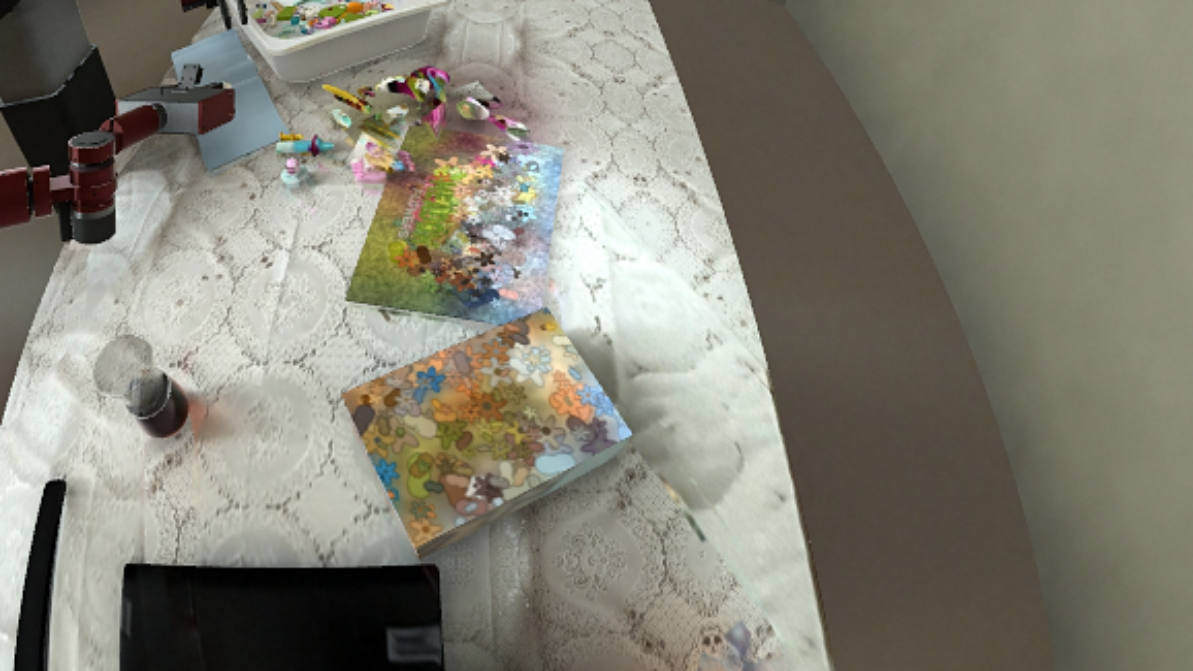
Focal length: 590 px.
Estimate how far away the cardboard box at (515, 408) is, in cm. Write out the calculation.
Real span ~ 21.5 cm
Edge pixels: (378, 477), (589, 371)
Apparent span = sqrt((589 - 378)**2 + (477 - 371)**2) = 236 px
Distance = focal length * real span / apparent span = 590 * 21.5 / 236 = 53.8 cm
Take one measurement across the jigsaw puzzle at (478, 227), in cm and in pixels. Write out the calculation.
Real span ~ 21.5 cm
Edge pixels: (375, 212), (550, 239)
Apparent span = sqrt((550 - 375)**2 + (239 - 212)**2) = 177 px
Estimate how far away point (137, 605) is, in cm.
38.9
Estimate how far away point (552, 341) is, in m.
0.56
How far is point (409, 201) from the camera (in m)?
0.68
